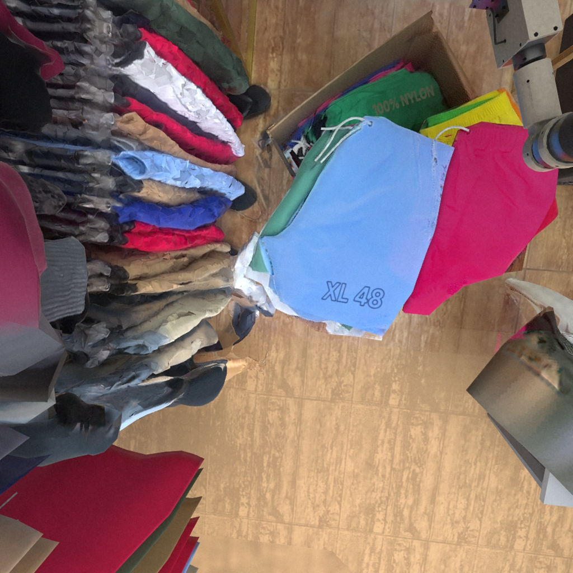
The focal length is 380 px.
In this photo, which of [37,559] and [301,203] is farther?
[301,203]

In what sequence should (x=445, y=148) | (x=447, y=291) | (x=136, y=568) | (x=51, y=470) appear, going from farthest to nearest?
(x=51, y=470) → (x=136, y=568) → (x=447, y=291) → (x=445, y=148)

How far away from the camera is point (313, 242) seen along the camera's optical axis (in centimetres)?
83.7

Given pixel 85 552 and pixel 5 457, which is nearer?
pixel 5 457

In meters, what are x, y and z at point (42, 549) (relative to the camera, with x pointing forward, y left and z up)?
(0.462, 0.294, -0.317)

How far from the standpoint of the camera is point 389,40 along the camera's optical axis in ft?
3.035

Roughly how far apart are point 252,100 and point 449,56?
0.649 meters

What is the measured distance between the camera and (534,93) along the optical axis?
49.1 centimetres

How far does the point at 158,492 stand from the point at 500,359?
930 mm

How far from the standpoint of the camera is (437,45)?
95.2 centimetres

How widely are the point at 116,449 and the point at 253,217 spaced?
0.866m

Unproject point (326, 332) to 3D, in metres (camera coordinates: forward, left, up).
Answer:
(0.950, -0.099, -0.114)

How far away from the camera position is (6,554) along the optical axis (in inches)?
16.02

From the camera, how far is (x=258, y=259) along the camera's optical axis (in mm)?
869

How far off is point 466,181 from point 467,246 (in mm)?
138

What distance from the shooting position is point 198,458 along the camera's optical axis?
45.11 inches

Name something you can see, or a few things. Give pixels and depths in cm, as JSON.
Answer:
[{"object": "light blue shorts", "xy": [337, 246], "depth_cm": 83.4}]

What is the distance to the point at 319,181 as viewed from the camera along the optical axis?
2.684 feet
